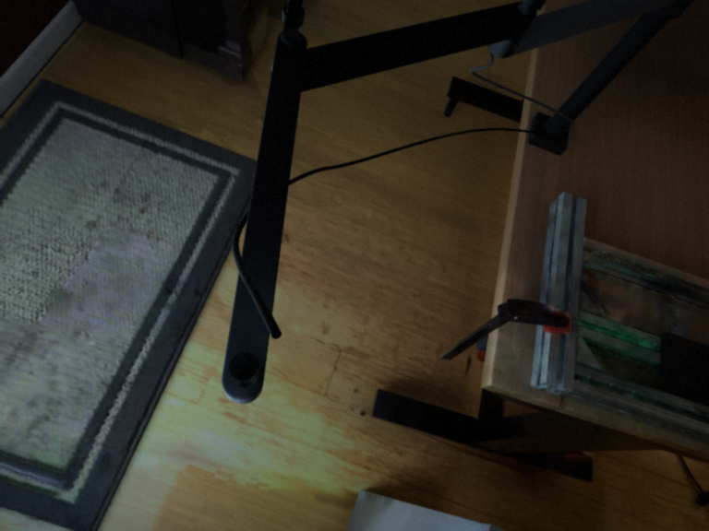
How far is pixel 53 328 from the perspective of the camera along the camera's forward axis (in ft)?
4.13

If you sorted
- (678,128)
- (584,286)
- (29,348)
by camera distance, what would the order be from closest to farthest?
1. (584,286)
2. (678,128)
3. (29,348)

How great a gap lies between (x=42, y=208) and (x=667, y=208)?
151.8 centimetres

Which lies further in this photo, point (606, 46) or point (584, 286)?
point (606, 46)

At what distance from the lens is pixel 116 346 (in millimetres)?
1274

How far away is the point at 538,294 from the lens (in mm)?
688

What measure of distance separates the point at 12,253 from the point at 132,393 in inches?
20.23

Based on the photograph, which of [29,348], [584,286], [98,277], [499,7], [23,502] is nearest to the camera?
[499,7]

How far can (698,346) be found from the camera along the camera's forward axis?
65.6 cm

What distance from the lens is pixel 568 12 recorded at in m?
0.48

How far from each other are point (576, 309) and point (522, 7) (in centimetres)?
39.5

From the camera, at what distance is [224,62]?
161.1 centimetres

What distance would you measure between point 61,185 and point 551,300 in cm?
137.8

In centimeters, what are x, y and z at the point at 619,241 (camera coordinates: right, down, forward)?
(41.4, -3.8, 75.2)

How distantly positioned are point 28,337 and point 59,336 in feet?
0.24

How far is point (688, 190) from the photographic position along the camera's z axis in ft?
2.70

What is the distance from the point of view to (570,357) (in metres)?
0.62

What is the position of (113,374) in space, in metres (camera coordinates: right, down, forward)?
(-0.624, 0.283, 1.246)

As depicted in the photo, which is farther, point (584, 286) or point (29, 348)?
point (29, 348)

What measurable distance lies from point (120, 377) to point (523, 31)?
121.8 cm

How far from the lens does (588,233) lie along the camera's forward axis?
29.36 inches

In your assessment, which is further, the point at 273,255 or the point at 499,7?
the point at 499,7

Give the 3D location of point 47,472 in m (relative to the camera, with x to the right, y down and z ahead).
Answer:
(-0.726, 0.490, 1.141)
